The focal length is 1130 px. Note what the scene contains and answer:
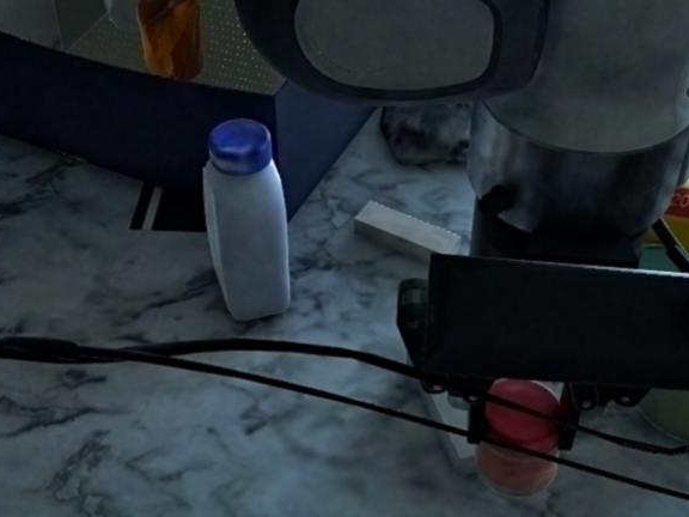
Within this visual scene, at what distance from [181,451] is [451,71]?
38.1cm

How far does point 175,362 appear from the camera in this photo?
1.655 feet

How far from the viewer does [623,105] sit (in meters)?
0.408

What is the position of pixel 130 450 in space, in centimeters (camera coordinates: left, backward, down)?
(13.2, -69.3, 11.8)

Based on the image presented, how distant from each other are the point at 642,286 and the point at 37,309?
1.579 feet

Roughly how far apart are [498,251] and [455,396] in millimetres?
123

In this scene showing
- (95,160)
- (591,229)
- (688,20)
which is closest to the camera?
(688,20)

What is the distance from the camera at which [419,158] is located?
2.908 feet

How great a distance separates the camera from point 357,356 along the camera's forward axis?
52.0 cm

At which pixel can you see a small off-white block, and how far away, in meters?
[394,229], 0.815 meters

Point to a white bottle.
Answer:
[254,281]

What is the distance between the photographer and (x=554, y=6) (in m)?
0.383

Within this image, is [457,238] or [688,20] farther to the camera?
[457,238]

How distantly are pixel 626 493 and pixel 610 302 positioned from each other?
11.28 inches

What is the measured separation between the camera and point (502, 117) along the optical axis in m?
0.430

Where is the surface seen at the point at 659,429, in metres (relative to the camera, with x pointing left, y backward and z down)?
(-0.196, -0.703, 0.106)

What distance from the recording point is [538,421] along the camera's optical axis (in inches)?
23.26

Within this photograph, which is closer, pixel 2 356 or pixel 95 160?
pixel 2 356

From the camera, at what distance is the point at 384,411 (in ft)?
1.586
